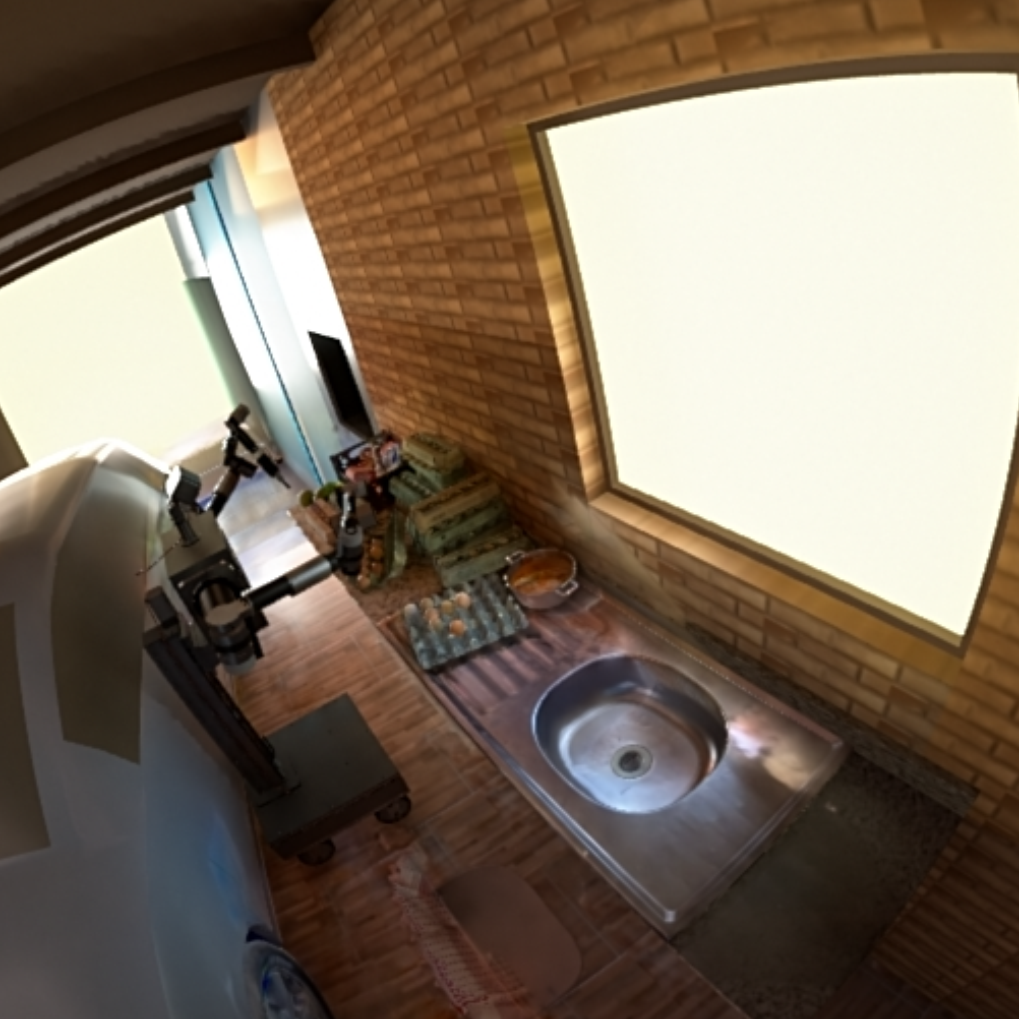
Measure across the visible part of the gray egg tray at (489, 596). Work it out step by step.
Real size ≈ 30.4 cm
Opposite edges: (411, 639), (512, 598)
Size in pixels = √((512 − 411)² + (639 − 598)²) = 109 px
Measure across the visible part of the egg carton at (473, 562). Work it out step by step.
Real size ≈ 28.8 cm
Opposite edges: (439, 577), (528, 540)
Size in pixels = √((528 − 439)² + (577 − 540)²) = 96 px
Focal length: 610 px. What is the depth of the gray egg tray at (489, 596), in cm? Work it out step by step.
Distance from the camera = focal length × real size / size in pixels = 610 × 30.4 / 109 = 170.1 cm
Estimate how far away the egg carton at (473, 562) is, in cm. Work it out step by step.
Distance from the camera = focal length × real size / size in pixels = 610 × 28.8 / 96 = 183.0 cm
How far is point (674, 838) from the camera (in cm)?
93.1
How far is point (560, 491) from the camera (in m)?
1.620
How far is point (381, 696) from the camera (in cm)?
277.6
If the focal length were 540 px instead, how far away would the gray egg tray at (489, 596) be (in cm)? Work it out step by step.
Distance from the camera = focal length × real size / size in pixels = 540 × 30.4 / 109 = 150.6 cm
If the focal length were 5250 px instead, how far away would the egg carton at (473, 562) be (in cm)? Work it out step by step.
Distance from the camera = focal length × real size / size in pixels = 5250 × 28.8 / 96 = 1575.0 cm
